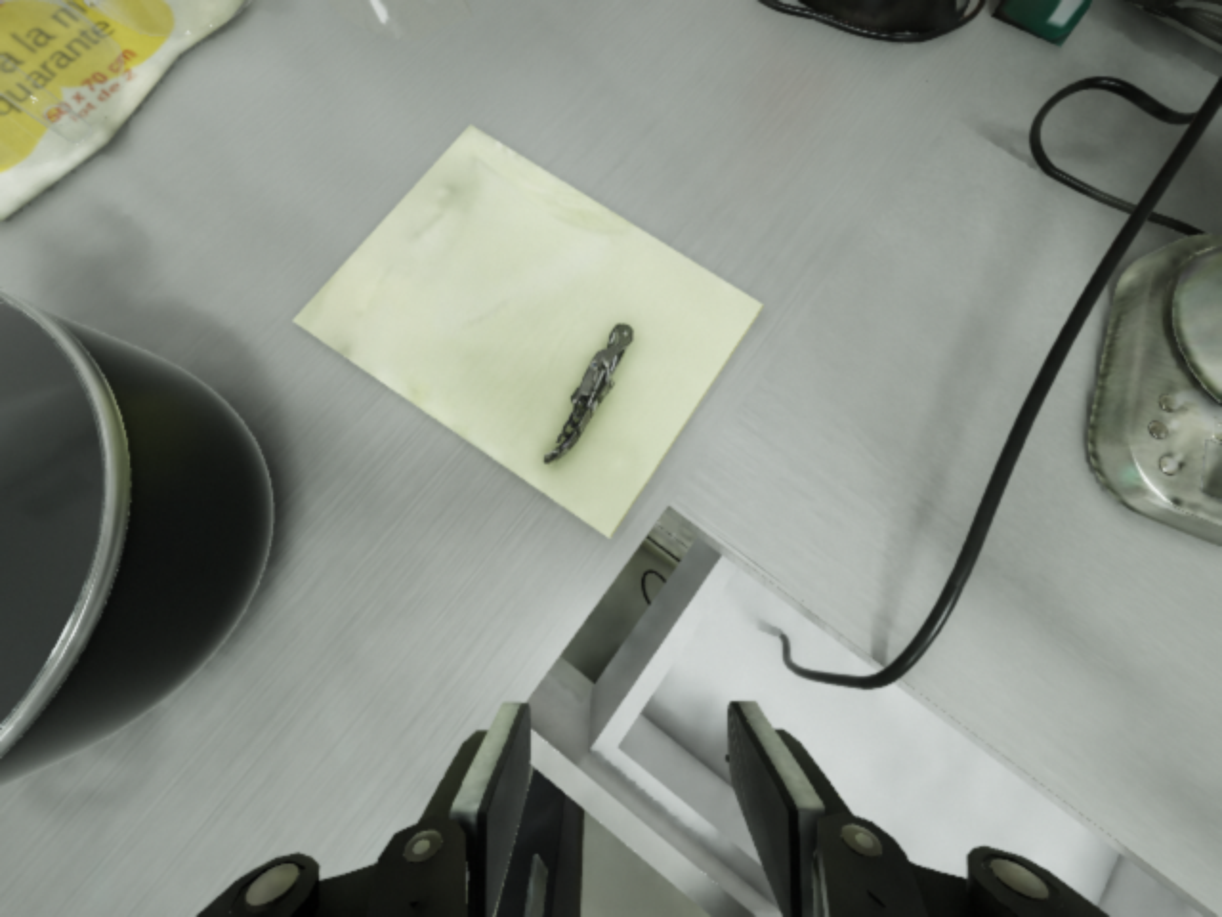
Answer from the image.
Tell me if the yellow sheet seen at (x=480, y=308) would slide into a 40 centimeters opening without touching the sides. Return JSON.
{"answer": true}
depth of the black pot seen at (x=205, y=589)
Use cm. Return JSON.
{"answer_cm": 20.9}
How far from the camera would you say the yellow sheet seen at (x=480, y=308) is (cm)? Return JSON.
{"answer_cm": 30.3}
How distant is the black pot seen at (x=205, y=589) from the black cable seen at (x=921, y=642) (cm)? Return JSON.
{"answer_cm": 39.6}
